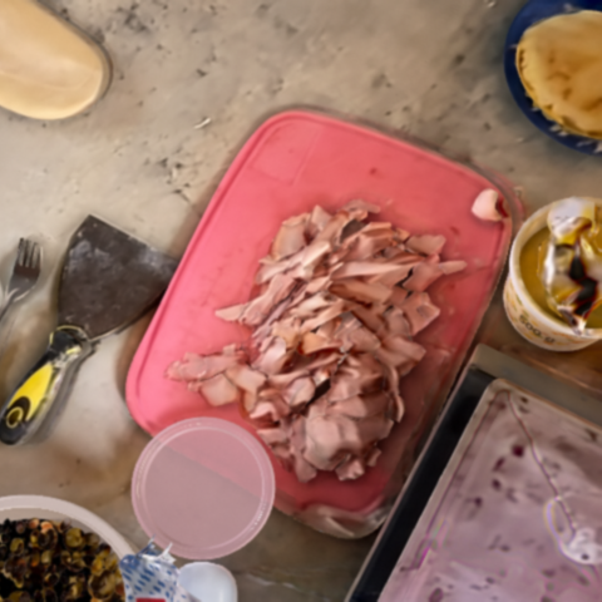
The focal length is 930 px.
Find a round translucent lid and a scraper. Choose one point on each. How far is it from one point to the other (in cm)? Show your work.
Round translucent lid: pixel (190, 488), depth ≈ 77.5 cm
Scraper: pixel (112, 284), depth ≈ 84.1 cm
Gap in the image plane ≈ 18.5 cm
Depth gap = 84.1 − 77.5 = 6.6 cm
Total distance = √(gap in the image plane² + depth gap²) = √(18.5² + 6.6²) = 19.6 cm
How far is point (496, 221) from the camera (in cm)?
81.3
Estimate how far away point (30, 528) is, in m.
0.740
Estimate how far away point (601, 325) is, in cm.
72.5
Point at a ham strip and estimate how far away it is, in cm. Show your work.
Pixel: (430, 266)
Edges: (406, 289), (440, 259)
Size in pixels = √((440 − 406)² + (289 − 259)²) = 45 px
Real size ≈ 4.0 cm
Distance = focal length × real size ÷ size in pixels = 930 × 4.0 ÷ 45 = 82.7 cm
